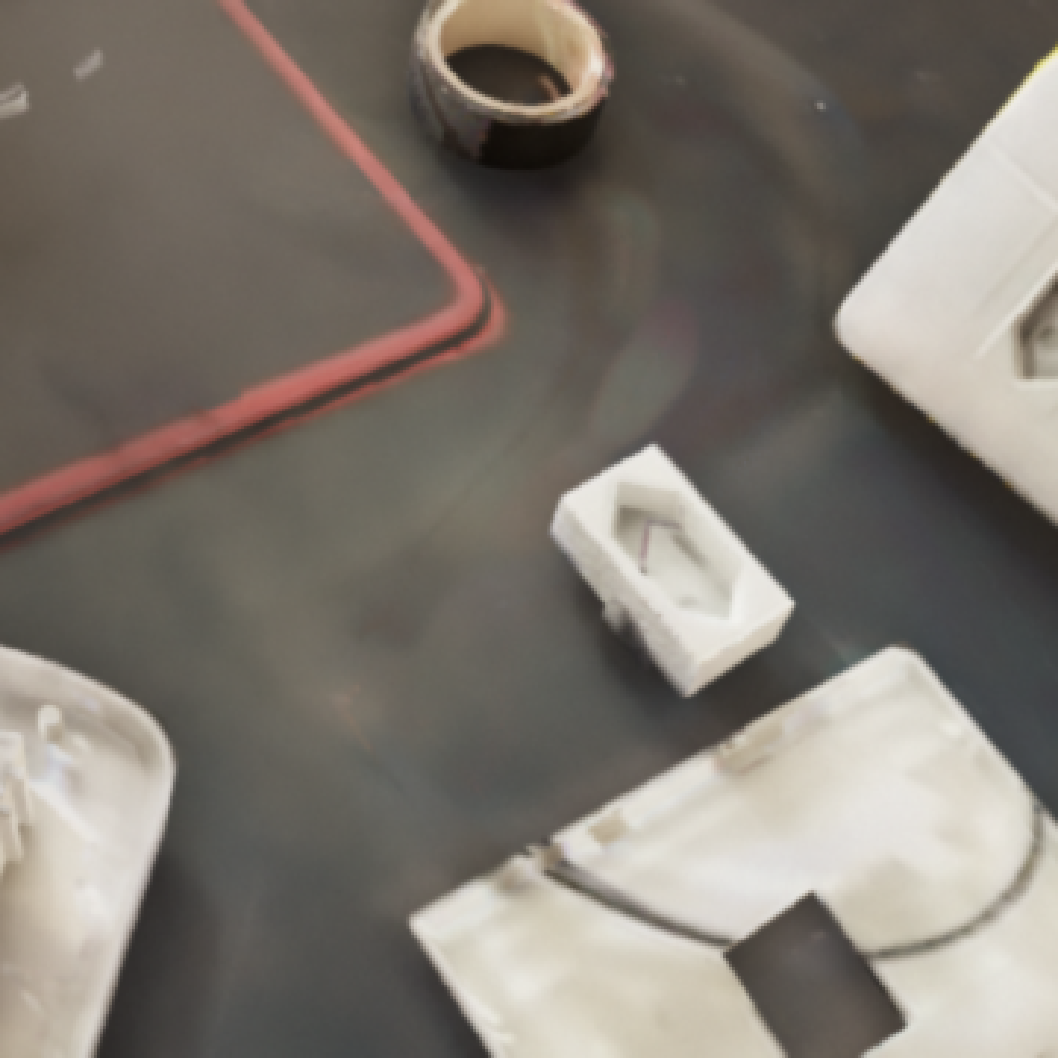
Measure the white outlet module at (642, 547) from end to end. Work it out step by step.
Actual size ≈ 4.5 cm
Edge pixels: (586, 482), (739, 660)
Apparent size = √((739 - 586)² + (660 - 482)²) = 235 px
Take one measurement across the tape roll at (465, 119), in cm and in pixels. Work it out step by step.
Actual size ≈ 4.6 cm
Edge pixels: (406, 85), (611, 85)
Apparent size = 611 - 406 = 205 px
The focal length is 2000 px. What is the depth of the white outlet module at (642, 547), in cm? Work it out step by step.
Depth = focal length × actual size / apparent size = 2000 × 4.5 / 235 = 38.3 cm
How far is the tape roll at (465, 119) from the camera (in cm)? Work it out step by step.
Depth = focal length × actual size / apparent size = 2000 × 4.6 / 205 = 44.9 cm
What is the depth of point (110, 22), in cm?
45.5
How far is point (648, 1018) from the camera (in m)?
0.349
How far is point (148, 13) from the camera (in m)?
0.459
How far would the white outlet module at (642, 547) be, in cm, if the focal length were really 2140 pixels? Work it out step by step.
Depth = focal length × actual size / apparent size = 2140 × 4.5 / 235 = 41.0 cm
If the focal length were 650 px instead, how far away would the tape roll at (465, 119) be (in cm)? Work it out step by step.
Depth = focal length × actual size / apparent size = 650 × 4.6 / 205 = 14.6 cm
